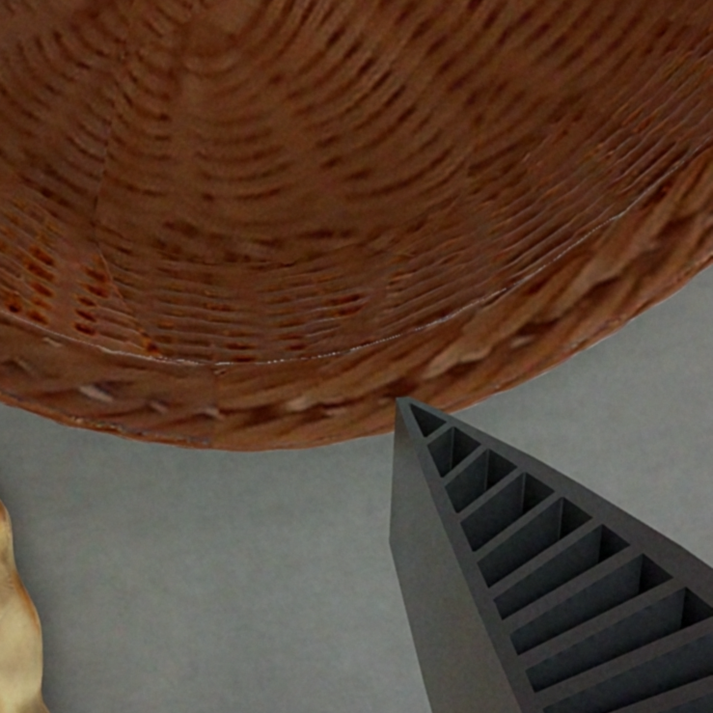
<question>Lining up with pixel [288, 392] — what's the left/right and up/down move for the gripper in inches?</question>
<answer>0.8 inches right / 0.0 inches up.</answer>
<question>Is the gripper more to the left than pixel [656, 342] is? (Y/N)</question>
<answer>Y.</answer>
<question>Along the gripper's forward direction, how far do the fingertips have left to pixel [656, 342] in inches?</question>
<answer>3.4 inches.</answer>
